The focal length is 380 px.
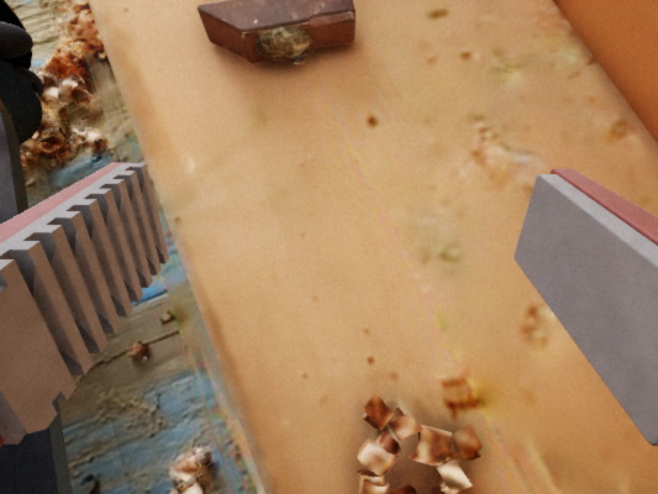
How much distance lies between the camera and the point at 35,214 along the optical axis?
5.1 cm

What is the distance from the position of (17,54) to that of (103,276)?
13.21 inches

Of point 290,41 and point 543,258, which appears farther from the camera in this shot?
point 290,41

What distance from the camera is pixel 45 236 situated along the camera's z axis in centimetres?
4.7

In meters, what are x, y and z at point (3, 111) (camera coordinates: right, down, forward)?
(-0.175, -0.073, 0.209)

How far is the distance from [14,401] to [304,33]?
169 mm

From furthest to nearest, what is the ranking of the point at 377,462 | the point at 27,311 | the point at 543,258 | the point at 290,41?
the point at 290,41
the point at 377,462
the point at 543,258
the point at 27,311

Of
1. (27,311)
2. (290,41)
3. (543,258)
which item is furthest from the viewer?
(290,41)

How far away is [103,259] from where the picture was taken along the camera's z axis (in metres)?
0.057

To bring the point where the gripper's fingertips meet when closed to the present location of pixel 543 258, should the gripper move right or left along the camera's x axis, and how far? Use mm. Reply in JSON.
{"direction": "right", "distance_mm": 35}

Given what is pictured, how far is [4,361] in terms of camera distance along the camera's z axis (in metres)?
0.040

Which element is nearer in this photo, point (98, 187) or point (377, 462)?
point (98, 187)

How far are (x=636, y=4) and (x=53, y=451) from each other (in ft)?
0.999

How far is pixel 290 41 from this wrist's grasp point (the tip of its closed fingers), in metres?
0.127

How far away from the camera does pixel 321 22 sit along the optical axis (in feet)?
0.546

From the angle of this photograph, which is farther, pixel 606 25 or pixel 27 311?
pixel 606 25

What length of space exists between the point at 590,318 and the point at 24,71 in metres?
0.395

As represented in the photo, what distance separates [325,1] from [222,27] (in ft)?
0.151

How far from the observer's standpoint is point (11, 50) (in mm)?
274

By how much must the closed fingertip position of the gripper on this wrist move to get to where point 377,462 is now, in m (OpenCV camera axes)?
(0.013, 0.076, 0.050)

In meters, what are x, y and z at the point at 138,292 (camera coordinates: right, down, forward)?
(-0.033, 0.008, 0.067)

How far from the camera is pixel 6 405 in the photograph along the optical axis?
0.041 metres

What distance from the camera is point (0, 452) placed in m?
0.164

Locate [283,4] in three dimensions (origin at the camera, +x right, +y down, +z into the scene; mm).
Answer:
(-20, -105, 166)

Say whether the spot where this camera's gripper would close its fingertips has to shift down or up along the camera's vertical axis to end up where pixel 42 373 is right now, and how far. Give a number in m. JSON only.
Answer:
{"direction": "down", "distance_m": 0.021}

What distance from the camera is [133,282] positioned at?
0.214 ft

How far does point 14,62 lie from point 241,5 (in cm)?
28.4
